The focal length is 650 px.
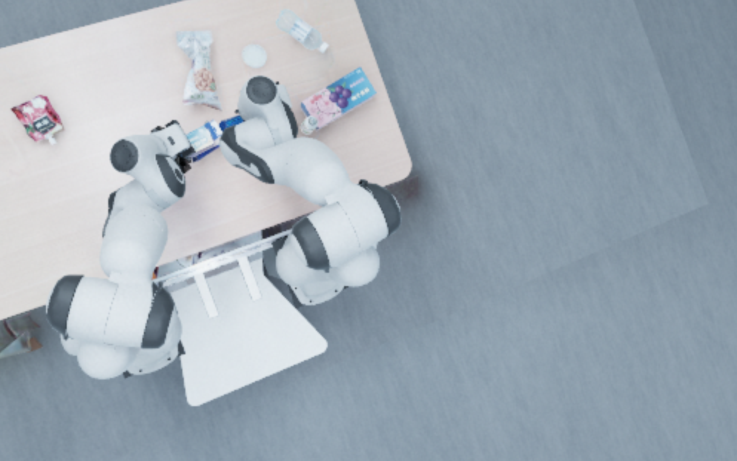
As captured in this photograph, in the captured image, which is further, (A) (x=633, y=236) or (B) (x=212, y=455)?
(A) (x=633, y=236)

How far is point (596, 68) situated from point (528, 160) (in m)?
0.55

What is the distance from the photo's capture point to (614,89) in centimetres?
298.5

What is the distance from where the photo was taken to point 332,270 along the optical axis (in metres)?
1.31

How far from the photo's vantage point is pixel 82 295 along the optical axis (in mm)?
1090

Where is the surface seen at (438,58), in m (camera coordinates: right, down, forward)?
(0.299, -0.739, 2.780)

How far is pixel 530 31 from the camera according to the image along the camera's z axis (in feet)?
9.49

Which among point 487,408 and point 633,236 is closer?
point 487,408

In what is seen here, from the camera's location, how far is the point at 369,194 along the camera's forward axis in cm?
122.7

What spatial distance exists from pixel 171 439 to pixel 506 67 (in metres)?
2.06

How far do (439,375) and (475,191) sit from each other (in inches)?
30.94

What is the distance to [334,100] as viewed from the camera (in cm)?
188.7

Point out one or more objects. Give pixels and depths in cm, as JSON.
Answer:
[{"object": "silver snack bag", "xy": [192, 40], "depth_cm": 181.4}, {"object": "clear bottle", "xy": [292, 24], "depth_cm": 185.6}, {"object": "red jelly drink pouch", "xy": [34, 114], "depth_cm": 169.9}]

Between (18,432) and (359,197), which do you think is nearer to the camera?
(359,197)

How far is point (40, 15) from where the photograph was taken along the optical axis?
2392 mm

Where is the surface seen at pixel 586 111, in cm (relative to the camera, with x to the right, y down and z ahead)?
(97.9, -53.4, 294.5)

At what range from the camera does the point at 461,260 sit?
9.096 ft

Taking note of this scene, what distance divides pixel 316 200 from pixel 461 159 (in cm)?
165.6
